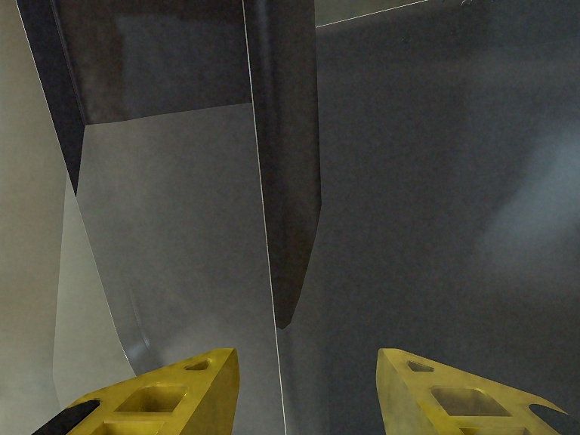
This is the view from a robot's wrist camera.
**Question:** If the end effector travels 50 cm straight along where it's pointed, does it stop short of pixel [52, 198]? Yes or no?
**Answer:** No

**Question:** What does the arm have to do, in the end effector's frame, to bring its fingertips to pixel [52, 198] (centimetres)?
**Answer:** left 26.1, then down 3.2, then forward 23.8

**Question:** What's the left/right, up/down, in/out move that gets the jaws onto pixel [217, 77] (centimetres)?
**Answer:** left 3.3, then up 7.7, then forward 5.4

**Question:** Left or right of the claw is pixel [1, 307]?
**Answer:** left

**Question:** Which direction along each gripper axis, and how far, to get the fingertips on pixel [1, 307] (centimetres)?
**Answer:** left 30.6, then down 13.3, then forward 18.8

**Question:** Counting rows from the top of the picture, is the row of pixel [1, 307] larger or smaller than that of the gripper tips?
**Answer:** Smaller

